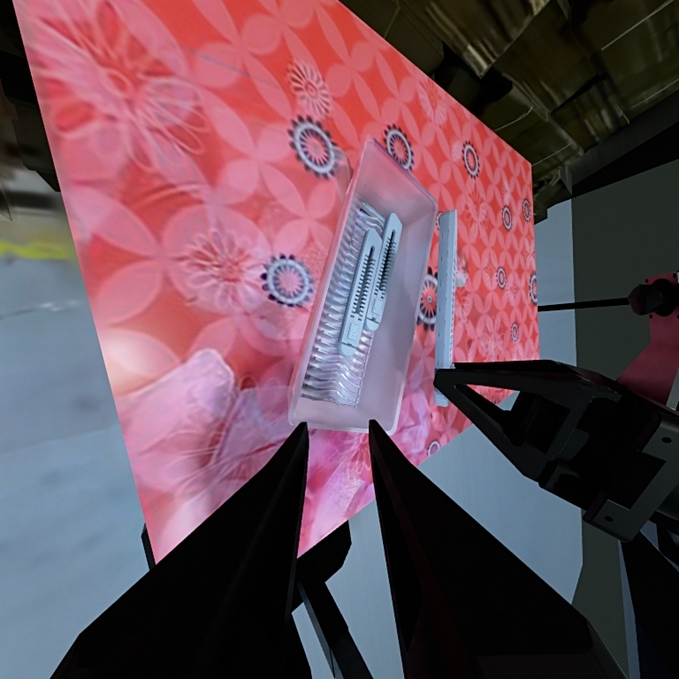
Of the spot at pixel <665, 101> and the gray utility knife near <447, 278>, the one with the larger depth is the spot at pixel <665, 101>.
From the viewpoint of this photo, the spot at pixel <661, 443> is 3.6 in away.
Measured point to point, the gray utility knife near <447, 278> and the spot at pixel <340, 648> are 29.9 in apart.
The distance from the camera to the spot at pixel <486, 103> comes out to 29.3 in.
